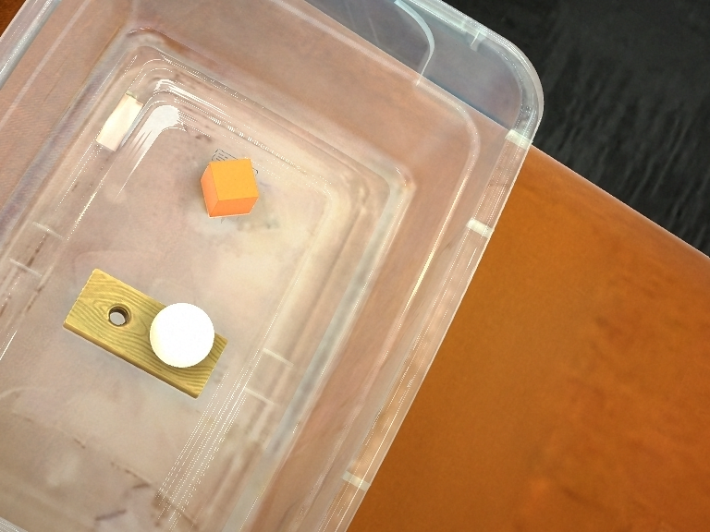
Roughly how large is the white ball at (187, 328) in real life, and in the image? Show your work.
True span ≈ 3.5 cm
Endpoints: (159, 357), (204, 312)
Span in pixels = sqrt((204 - 159)^2 + (357 - 312)^2) = 64 px
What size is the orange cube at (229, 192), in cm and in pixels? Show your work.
True span ≈ 3.4 cm
Endpoints: (227, 160), (232, 215)
Span in pixels = sqrt((232 - 227)^2 + (215 - 160)^2) = 55 px
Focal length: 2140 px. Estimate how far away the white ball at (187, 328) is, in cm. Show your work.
Depth = focal length * true span / span in pixels = 2140 * 3.5 / 64 = 117.0 cm
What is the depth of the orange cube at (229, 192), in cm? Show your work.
Depth = focal length * true span / span in pixels = 2140 * 3.4 / 55 = 132.3 cm
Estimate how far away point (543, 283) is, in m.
1.33
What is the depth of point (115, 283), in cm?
122.0
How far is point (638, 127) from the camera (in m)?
1.96
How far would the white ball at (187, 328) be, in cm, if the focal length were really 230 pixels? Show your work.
Depth = focal length * true span / span in pixels = 230 * 3.5 / 64 = 12.6 cm
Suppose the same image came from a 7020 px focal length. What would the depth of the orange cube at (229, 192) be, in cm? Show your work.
Depth = focal length * true span / span in pixels = 7020 * 3.4 / 55 = 434.0 cm
